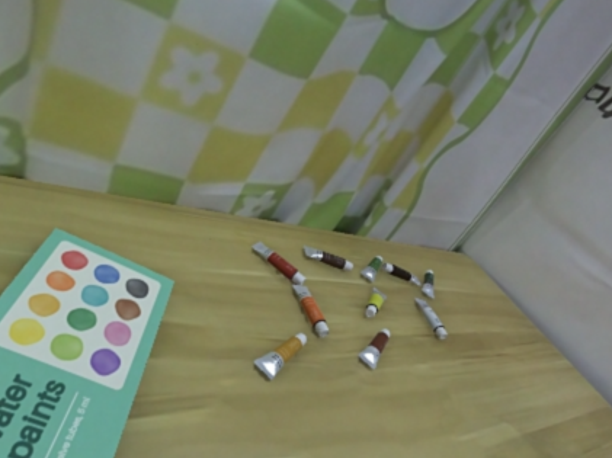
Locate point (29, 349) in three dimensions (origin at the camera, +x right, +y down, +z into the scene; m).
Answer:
(-0.152, 0.067, 0.267)

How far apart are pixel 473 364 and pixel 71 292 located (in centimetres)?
46.0

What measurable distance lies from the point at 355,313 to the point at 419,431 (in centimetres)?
13.9

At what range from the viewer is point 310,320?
0.469 metres

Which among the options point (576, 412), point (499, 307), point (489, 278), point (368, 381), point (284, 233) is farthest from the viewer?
point (489, 278)

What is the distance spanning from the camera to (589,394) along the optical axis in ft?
2.345

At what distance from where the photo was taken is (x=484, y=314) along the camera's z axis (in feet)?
2.403

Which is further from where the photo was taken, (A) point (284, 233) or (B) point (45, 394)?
(A) point (284, 233)

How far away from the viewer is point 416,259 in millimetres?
754

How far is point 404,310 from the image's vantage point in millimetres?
602

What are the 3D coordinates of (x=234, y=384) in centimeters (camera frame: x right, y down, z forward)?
(-5.2, 11.4, 35.9)

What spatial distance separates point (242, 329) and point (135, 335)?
11.2 centimetres

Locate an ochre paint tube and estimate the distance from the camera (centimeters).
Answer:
(269, 365), 38.4 centimeters

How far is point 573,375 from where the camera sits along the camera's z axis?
0.737 meters

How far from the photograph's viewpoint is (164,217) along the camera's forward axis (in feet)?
1.563

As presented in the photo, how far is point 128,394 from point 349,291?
1.057ft

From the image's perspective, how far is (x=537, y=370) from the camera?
68.1cm

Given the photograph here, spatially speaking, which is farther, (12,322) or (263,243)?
(263,243)
